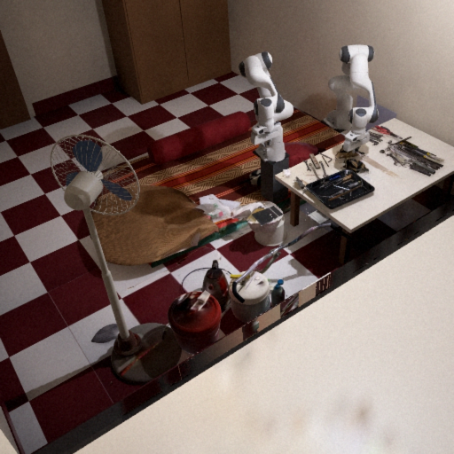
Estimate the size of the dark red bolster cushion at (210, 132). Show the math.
True size ~ 91.2 cm
Endpoints: (149, 155), (249, 119)
Size in pixels = sqrt((249 - 149)**2 + (155 - 119)**2) = 106 px
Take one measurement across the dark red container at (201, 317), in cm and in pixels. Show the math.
True size ~ 28.2 cm
Endpoints: (172, 332), (220, 308)
Size in pixels = sqrt((220 - 172)**2 + (332 - 308)**2) = 54 px
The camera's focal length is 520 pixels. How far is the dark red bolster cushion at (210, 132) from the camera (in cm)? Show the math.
Depth = focal length * true size / size in pixels = 520 * 91.2 / 106 = 447.4 cm
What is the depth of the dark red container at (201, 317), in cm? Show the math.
Depth = focal length * true size / size in pixels = 520 * 28.2 / 54 = 271.6 cm
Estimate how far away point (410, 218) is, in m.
3.621
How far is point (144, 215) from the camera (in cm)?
359.7
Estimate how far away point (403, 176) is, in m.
3.349
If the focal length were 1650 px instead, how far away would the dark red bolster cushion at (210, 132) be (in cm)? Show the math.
Depth = focal length * true size / size in pixels = 1650 * 91.2 / 106 = 1419.6 cm
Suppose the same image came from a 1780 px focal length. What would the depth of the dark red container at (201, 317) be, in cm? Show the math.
Depth = focal length * true size / size in pixels = 1780 * 28.2 / 54 = 929.6 cm
